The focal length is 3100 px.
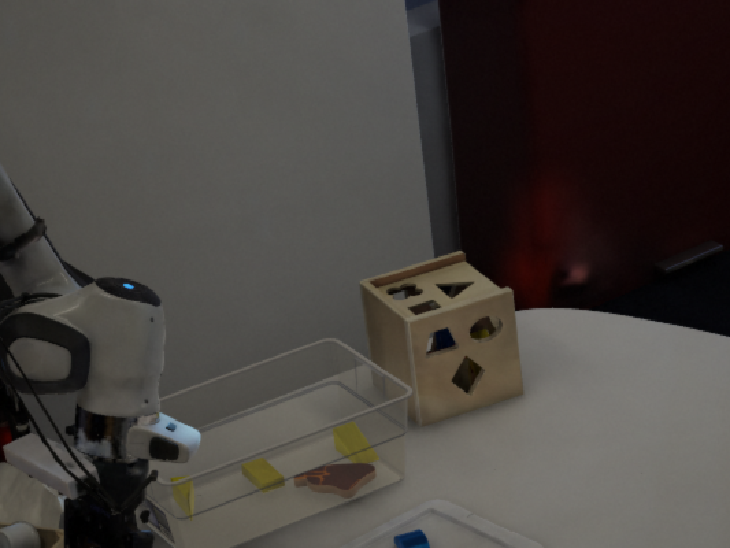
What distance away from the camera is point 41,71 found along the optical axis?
4.739m

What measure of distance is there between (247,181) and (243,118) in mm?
108

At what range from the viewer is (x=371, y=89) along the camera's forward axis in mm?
5104

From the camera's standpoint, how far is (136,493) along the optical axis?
318.3cm

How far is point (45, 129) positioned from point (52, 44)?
134 millimetres

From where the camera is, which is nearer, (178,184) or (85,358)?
(85,358)

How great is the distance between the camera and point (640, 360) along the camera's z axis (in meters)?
3.814

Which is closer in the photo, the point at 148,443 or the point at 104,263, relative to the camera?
the point at 148,443

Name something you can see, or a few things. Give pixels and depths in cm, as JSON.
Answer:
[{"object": "wooden shape sorter box", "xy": [393, 348], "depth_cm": 373.5}]

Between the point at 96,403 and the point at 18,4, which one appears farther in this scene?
the point at 18,4

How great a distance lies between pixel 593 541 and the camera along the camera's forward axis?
11.270 feet

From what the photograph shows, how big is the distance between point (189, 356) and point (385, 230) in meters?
0.411

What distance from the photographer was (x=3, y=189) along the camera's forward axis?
327.4cm

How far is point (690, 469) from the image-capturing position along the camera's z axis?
3556 millimetres

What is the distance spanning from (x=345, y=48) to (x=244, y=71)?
19.4 cm

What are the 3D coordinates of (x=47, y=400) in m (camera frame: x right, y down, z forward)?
(-0.504, 0.201, 4.921)

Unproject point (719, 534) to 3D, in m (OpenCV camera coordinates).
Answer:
(0.390, 0.287, 3.415)

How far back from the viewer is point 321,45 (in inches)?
197.64
